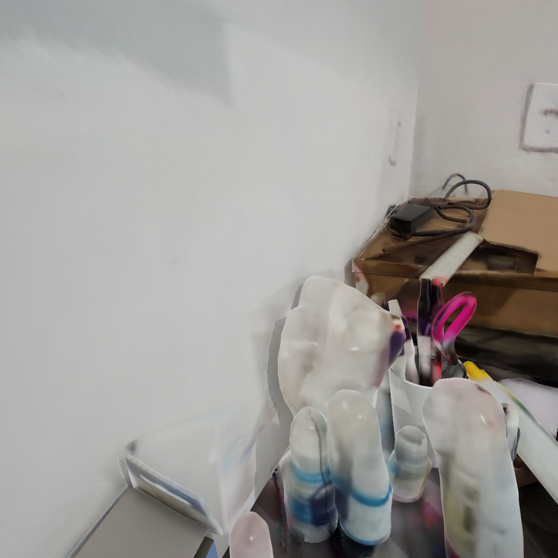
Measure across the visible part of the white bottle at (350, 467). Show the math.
Actual size ~ 3.8 cm
Edges: (330, 471), (385, 463)
Apparent size = sqrt((385 - 330)**2 + (471 - 463)**2) = 56 px
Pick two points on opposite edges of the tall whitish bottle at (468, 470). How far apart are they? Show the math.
Actual size ~ 4.5 cm
Edges: (439, 475), (512, 463)
Apparent size = sqrt((512 - 439)**2 + (475 - 463)**2) = 74 px
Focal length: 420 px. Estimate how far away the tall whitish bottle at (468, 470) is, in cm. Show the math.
Depth = focal length * actual size / apparent size = 420 * 4.5 / 74 = 25.5 cm
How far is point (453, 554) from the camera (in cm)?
27.4
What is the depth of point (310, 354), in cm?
31.3
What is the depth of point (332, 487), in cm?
29.8
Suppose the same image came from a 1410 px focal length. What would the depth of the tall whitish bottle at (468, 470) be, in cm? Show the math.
Depth = focal length * actual size / apparent size = 1410 * 4.5 / 74 = 85.7 cm
